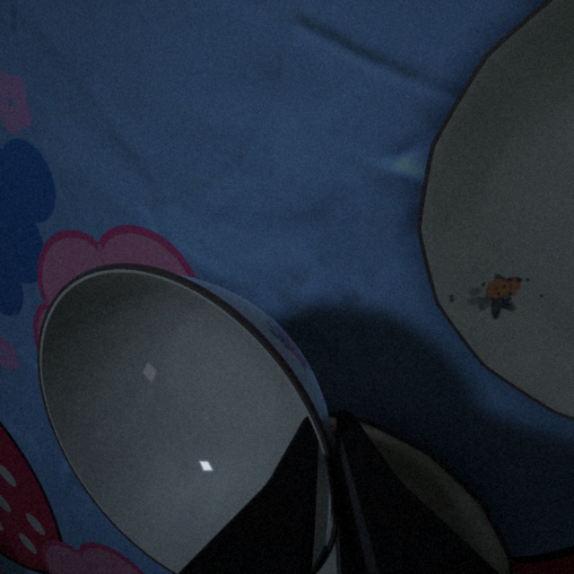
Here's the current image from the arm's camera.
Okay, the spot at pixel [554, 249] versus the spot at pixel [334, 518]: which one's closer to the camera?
spot at pixel [334, 518]
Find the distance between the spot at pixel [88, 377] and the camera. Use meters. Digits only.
0.133
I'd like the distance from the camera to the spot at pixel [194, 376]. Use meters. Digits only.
0.138
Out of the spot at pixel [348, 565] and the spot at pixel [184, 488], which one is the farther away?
spot at pixel [184, 488]
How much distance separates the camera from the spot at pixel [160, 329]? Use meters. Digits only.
0.133
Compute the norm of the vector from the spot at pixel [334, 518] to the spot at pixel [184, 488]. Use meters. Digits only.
0.066
